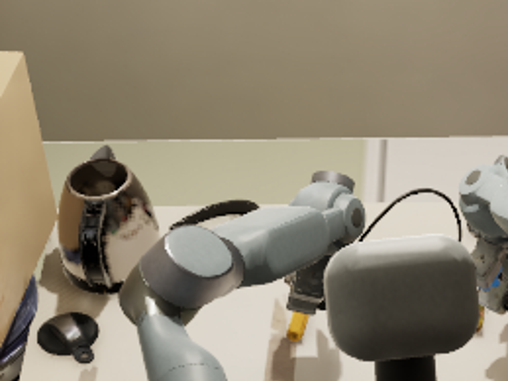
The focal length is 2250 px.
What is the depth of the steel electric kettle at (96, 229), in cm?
350.7
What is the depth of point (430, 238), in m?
2.227
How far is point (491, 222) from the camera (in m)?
2.992
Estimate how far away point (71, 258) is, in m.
3.309
